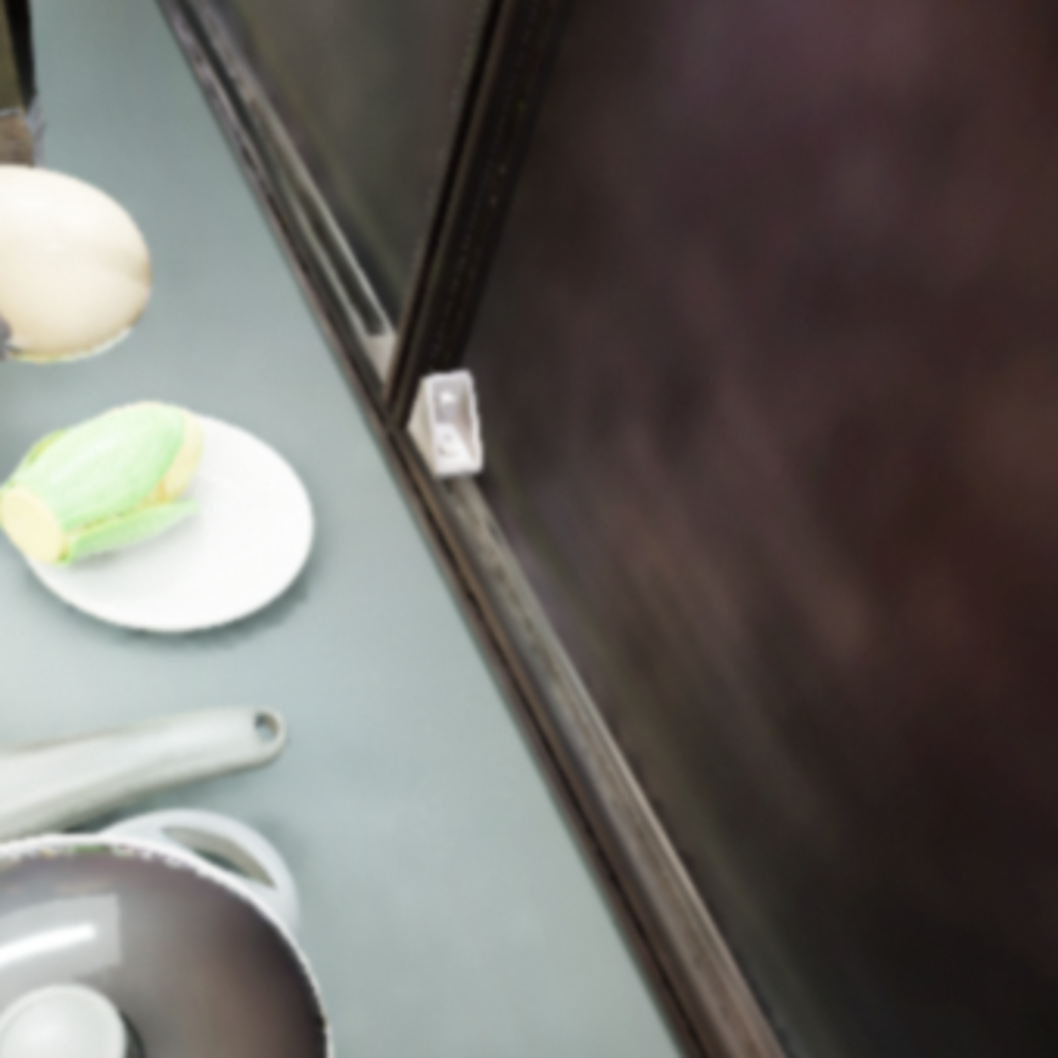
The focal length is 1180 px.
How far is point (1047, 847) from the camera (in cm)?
25.9
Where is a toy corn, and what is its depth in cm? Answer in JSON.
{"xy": [119, 452], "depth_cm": 38.4}
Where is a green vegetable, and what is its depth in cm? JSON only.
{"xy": [45, 533], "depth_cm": 37.6}
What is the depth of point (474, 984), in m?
0.359
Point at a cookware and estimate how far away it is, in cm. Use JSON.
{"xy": [185, 832], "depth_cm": 31.3}
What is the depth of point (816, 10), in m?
0.271
